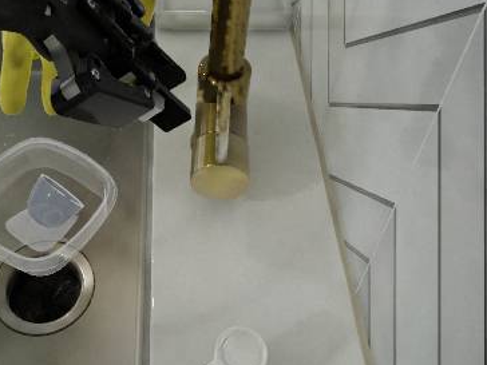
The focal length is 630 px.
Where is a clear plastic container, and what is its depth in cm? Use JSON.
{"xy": [35, 153], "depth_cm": 81.9}
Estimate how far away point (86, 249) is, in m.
0.754
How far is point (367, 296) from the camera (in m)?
0.426
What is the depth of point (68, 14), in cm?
31.9
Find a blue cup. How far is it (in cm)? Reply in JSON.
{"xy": [52, 210], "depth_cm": 73.9}
